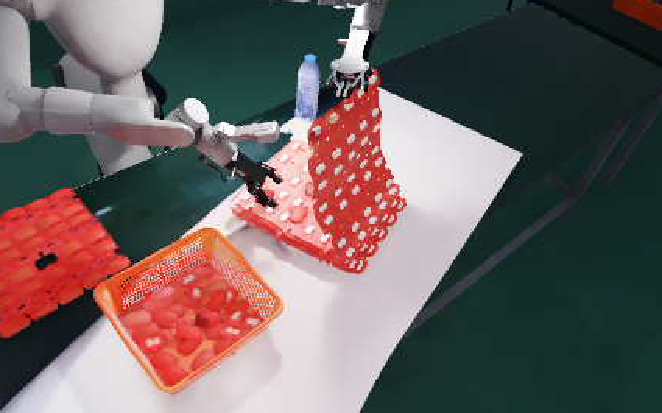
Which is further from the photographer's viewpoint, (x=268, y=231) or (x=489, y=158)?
(x=489, y=158)

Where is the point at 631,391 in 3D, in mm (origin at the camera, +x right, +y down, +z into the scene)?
(1134, 698, 1986)

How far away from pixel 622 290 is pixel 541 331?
48.3 cm

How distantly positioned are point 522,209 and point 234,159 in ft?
6.110

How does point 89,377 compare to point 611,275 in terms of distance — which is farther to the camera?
point 611,275

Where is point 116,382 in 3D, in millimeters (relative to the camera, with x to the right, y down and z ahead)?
(-412, 337, 1011)

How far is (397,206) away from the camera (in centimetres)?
137.2

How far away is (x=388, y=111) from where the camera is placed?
167.3 centimetres

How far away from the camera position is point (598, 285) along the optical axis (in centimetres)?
230.7

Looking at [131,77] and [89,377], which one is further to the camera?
[131,77]

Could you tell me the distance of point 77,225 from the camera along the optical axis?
1.263m

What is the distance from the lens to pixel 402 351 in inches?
78.98

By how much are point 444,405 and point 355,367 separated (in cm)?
95.3

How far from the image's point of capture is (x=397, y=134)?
5.242 ft

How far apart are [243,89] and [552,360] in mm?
2106

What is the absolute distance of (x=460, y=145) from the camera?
5.222 feet

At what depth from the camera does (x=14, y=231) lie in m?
1.236
